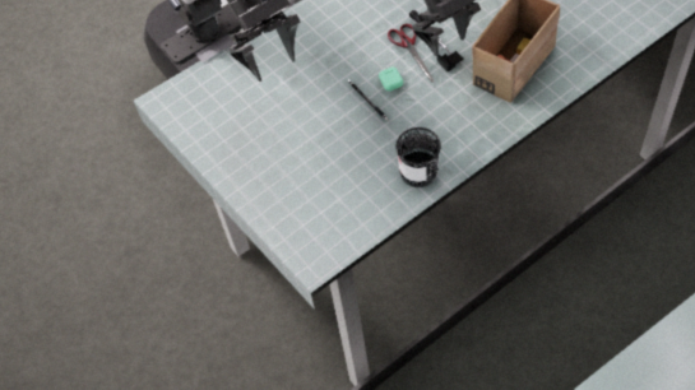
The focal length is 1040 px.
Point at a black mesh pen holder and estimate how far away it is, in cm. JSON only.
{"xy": [417, 170], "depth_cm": 205.2}
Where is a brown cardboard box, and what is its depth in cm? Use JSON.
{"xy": [534, 27], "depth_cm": 228.2}
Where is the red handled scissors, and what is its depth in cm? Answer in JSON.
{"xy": [420, 64], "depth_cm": 227.6}
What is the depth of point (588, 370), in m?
2.68
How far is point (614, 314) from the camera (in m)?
2.76
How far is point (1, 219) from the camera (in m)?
2.97
